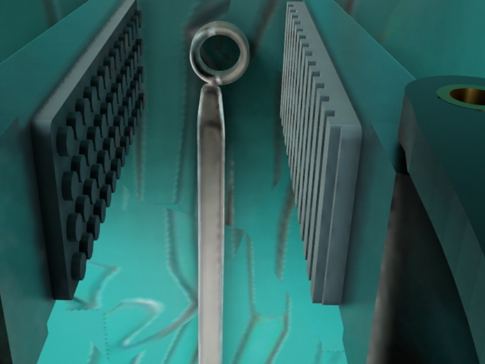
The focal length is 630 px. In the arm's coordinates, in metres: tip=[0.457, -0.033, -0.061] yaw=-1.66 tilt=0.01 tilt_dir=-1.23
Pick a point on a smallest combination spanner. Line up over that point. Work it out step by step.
Smallest combination spanner: pixel (212, 187)
Going straight down, the gripper lands at: (214, 42)
Gap right in the picture ≈ 0.000 m
Gap up in the picture ≈ -0.031 m
Picture right, in the arm's axes = (cos(yaw), sin(yaw)) = (cos(-1.66), sin(-1.66)) = (-0.089, -0.996)
Picture up, in the arm's axes = (-sin(yaw), cos(yaw)) = (0.996, -0.089)
Move = gap right * picture right + gap up * picture up = 0.000 * (-0.089, -0.996) + (-0.031) * (0.996, -0.089) = (-0.031, 0.003) m
Target = tip + move = (0.457, -0.033) + (-0.031, 0.003) = (0.426, -0.030) m
Distance to move = sqrt((-0.031)^2 + 0.003^2) = 0.031 m
Lined up before the move (within 0.02 m)? 0.031 >= 0.02, so no
